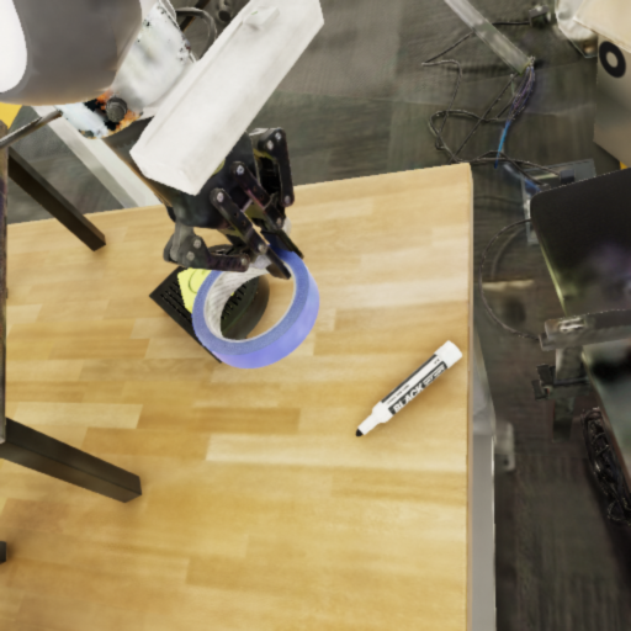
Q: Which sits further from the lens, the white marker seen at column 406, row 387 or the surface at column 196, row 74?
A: white marker seen at column 406, row 387
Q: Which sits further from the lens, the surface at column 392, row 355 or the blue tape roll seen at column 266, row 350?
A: surface at column 392, row 355
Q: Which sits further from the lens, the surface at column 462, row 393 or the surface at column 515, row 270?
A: surface at column 515, row 270
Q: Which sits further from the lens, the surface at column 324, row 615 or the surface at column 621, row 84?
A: surface at column 621, row 84
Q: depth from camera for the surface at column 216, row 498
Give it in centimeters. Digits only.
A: 51.6
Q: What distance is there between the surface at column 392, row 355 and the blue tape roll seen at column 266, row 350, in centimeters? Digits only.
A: 15.0
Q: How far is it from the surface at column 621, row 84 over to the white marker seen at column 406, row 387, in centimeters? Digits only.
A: 112.0
